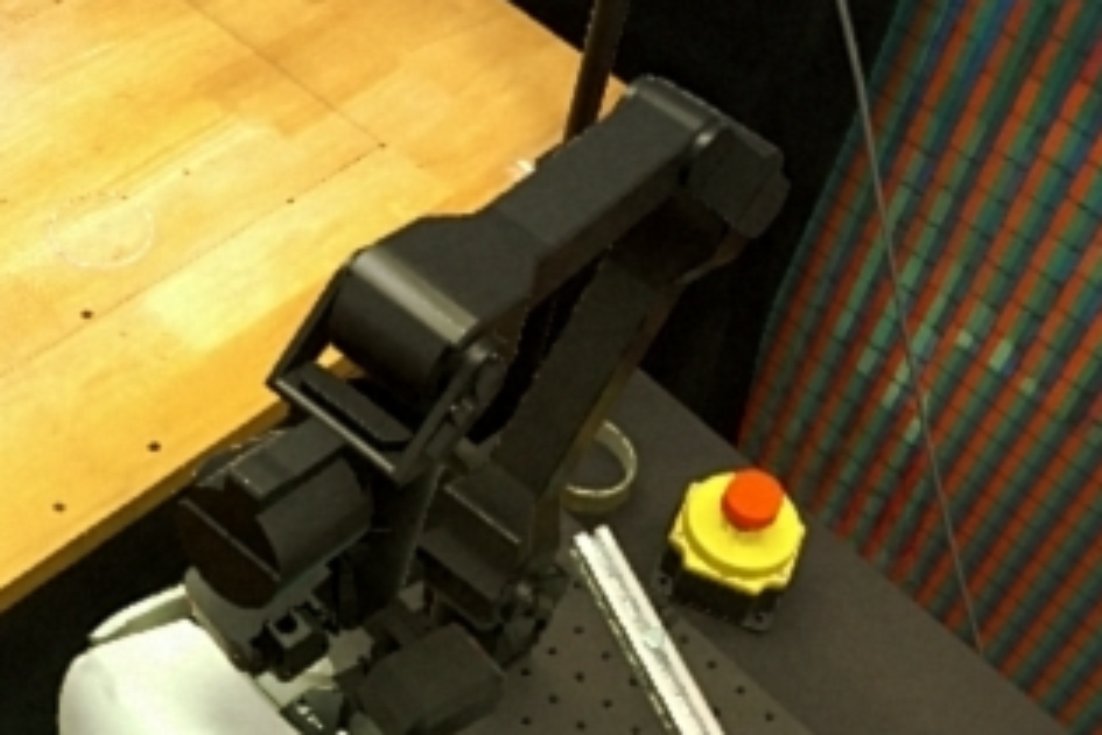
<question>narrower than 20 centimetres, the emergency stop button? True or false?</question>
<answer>True</answer>
